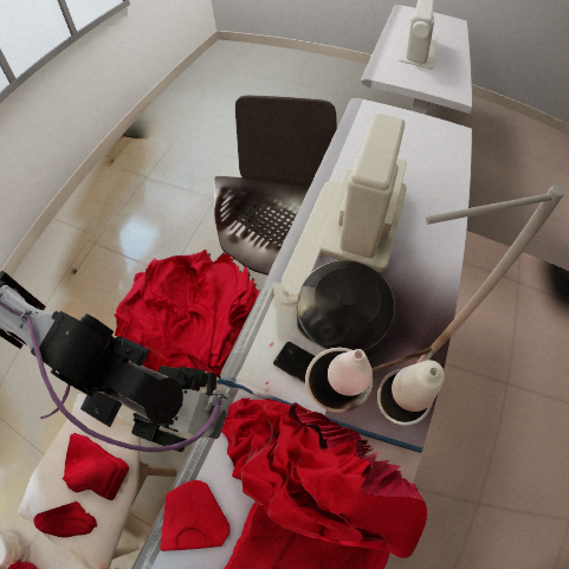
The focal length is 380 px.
distance the cream cushioned seat at (x=101, y=557) to the round black disc at (x=354, y=322) ... 1.05 metres
farther object (the cream cushioned seat at (x=101, y=557) | the surface at (x=299, y=547)) ... the cream cushioned seat at (x=101, y=557)
the red fabric at (x=193, y=504) depth ... 0.73 metres
measured depth of the round black disc at (x=354, y=322) ... 0.87 metres
the surface at (x=289, y=433) distance to camera ... 0.67 metres
distance camera to the surface at (x=82, y=341) ... 0.38 metres
